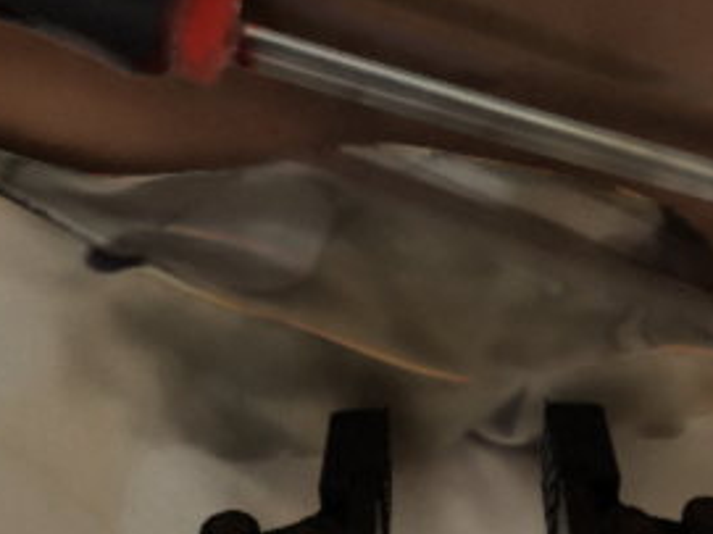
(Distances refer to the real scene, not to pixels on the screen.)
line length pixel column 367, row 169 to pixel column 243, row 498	61 mm
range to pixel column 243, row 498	187 mm
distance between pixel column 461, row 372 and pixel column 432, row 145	36 mm
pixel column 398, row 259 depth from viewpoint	165 mm
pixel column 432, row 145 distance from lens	161 mm
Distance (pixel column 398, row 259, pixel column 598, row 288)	30 mm
